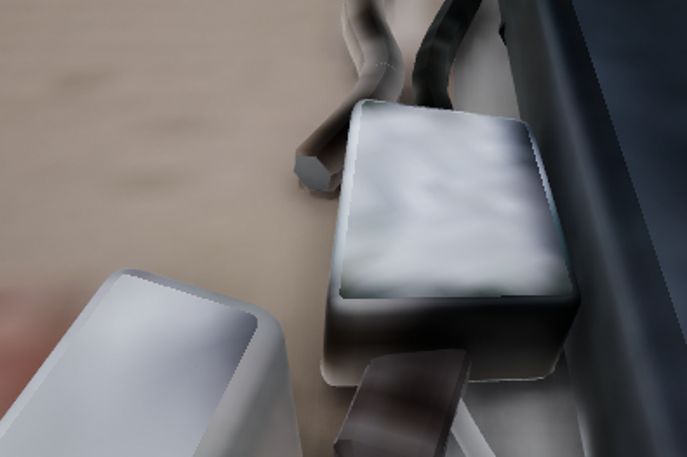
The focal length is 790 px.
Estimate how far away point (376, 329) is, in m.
0.12
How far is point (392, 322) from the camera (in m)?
0.12
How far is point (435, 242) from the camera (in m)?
0.13
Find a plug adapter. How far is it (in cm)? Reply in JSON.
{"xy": [426, 231], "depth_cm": 13.3}
